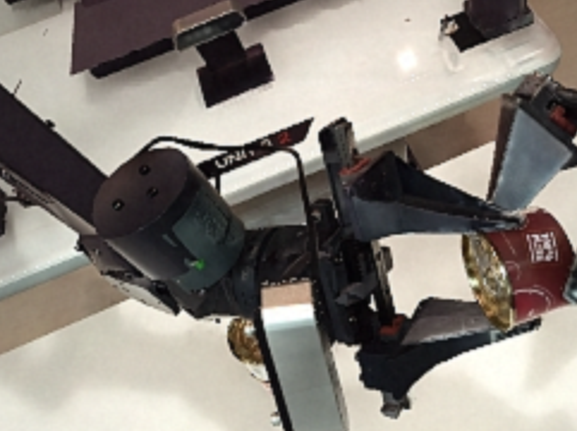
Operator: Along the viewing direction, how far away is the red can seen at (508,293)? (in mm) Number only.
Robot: 297
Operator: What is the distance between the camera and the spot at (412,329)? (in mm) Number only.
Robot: 362
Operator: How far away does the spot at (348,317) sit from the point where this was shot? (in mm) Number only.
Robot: 366
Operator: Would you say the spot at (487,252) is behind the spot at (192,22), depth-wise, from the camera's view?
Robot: No.
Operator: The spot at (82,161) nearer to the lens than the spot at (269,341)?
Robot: No.
